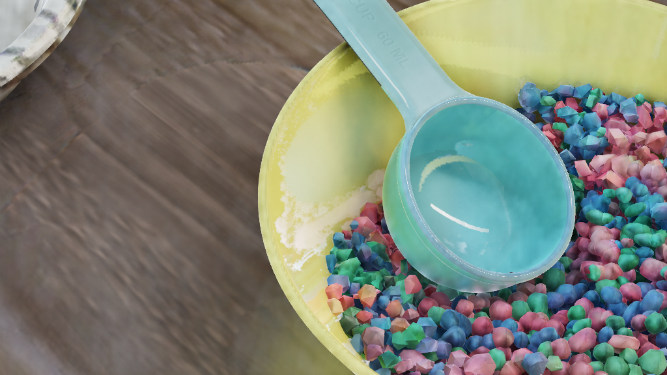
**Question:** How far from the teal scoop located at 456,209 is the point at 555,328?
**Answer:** about 6.2 centimetres

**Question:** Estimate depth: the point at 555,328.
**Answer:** about 42.1 centimetres

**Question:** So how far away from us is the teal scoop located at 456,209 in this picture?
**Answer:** about 46.5 centimetres

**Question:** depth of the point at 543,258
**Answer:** about 44.0 centimetres

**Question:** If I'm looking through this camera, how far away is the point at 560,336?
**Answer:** about 42.1 centimetres

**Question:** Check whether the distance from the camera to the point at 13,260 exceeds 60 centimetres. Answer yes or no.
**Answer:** no

